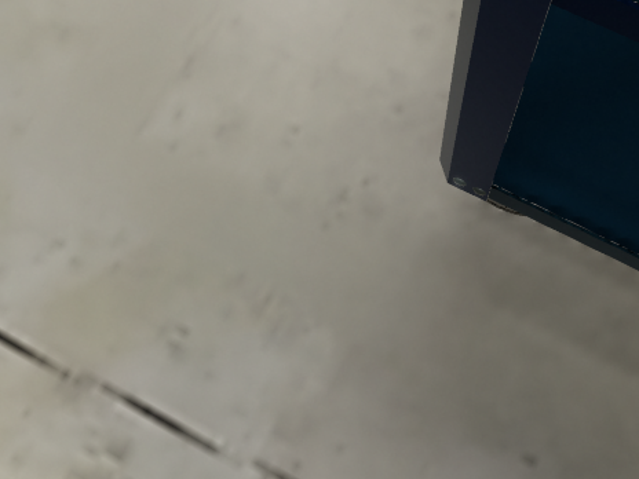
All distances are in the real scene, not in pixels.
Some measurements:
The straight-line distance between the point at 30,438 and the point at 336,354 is 31 centimeters.
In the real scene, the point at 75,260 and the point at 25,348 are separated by 10 centimeters, point to point.
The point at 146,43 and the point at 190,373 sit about 36 centimeters from each other.
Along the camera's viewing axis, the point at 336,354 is 98 centimeters out.
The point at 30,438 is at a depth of 97 centimeters.
